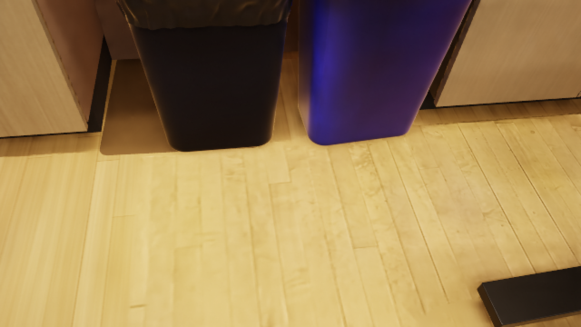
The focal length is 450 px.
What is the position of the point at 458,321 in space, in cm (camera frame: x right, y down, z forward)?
(35.7, 33.4, 95.1)

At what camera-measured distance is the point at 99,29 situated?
1296mm

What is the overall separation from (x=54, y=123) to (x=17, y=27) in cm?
26.4

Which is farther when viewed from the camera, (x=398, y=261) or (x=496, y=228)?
(x=496, y=228)

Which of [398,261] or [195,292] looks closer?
[195,292]

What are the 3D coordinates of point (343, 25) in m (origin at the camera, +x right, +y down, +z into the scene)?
(0.108, -0.281, 0.916)

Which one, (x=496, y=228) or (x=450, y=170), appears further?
(x=450, y=170)

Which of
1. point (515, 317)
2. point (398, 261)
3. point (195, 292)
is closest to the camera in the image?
point (515, 317)

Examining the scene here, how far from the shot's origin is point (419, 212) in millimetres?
1122

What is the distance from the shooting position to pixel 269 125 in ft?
3.85

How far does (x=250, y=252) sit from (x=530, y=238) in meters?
0.68

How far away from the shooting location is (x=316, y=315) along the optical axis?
3.089 feet

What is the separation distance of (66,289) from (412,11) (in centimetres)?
92.7

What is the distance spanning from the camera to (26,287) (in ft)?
3.10

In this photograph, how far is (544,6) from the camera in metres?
1.03

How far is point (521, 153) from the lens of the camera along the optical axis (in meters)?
1.27

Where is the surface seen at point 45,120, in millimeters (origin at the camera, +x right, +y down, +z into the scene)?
(-581, -102, 1065)

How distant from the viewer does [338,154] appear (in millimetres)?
1225

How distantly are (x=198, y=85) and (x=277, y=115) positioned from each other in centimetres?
34.4

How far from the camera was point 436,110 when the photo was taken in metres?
1.36

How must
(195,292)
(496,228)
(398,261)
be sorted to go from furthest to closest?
(496,228) → (398,261) → (195,292)

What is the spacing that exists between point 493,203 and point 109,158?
1.00 m

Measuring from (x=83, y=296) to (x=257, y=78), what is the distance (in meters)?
0.60
